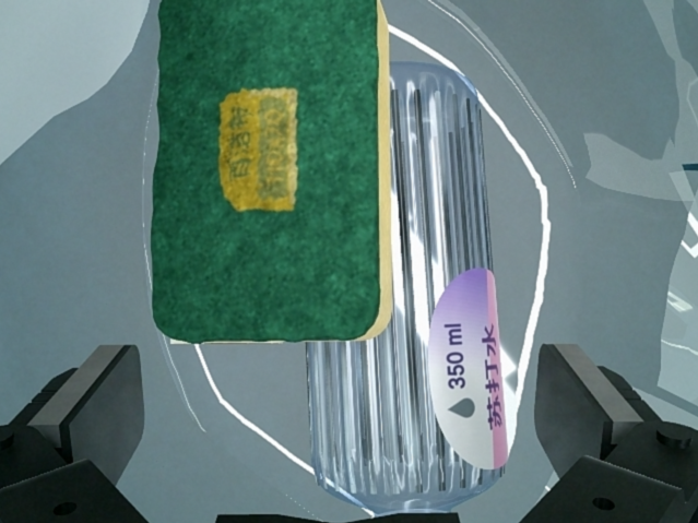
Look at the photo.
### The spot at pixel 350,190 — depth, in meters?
0.190 m

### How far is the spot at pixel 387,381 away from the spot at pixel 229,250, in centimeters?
6.2 cm

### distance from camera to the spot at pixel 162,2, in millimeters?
210 mm

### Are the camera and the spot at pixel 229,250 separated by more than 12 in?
no

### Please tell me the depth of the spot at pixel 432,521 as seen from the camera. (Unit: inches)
3.4 in

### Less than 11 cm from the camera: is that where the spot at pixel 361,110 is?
no

